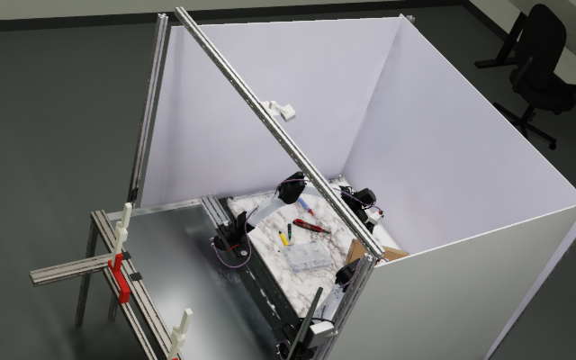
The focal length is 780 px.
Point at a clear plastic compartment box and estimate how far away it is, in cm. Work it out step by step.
Position in the image: (318, 260)
Edge pixels: (285, 260), (328, 253)
Size in the image = √((328 − 285)² + (260 − 253)²) = 44 px
Real size ≈ 20.8 cm
Distance = focal length × real size ÷ size in the image = 780 × 20.8 ÷ 44 = 368.7 cm
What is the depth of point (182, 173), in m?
3.50
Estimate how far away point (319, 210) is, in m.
3.85
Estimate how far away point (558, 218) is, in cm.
280.4
